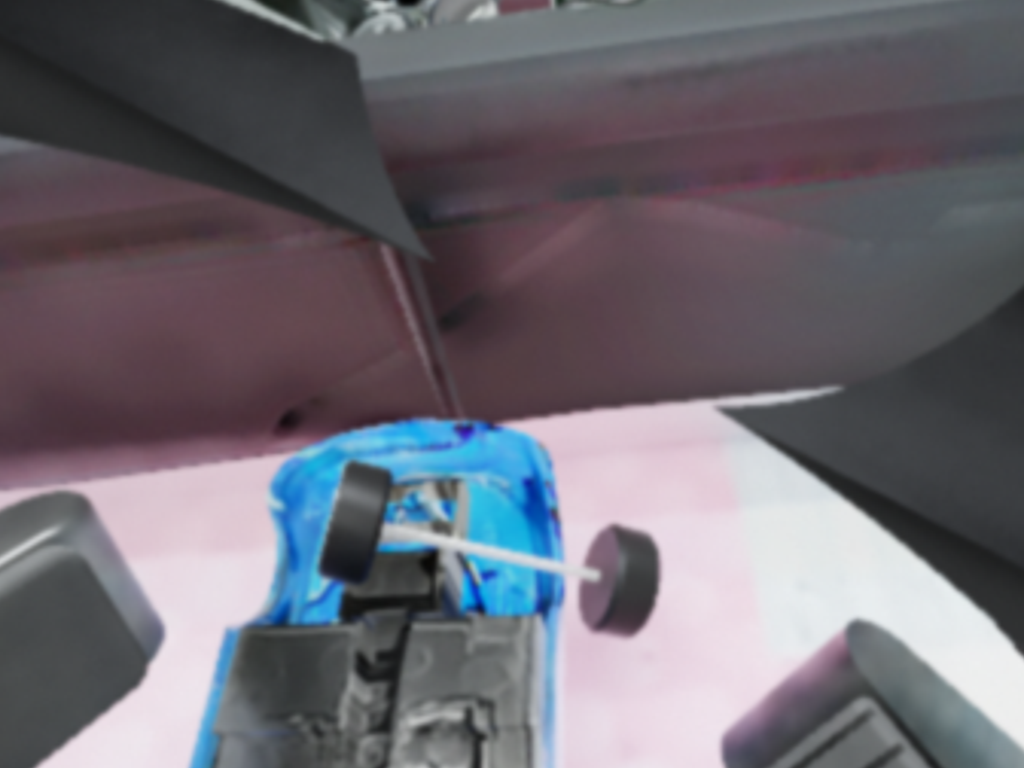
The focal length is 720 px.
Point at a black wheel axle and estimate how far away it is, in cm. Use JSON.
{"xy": [635, 568], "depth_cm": 12.3}
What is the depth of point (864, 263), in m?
0.135
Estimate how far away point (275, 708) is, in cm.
11.0
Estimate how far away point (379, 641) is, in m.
0.121
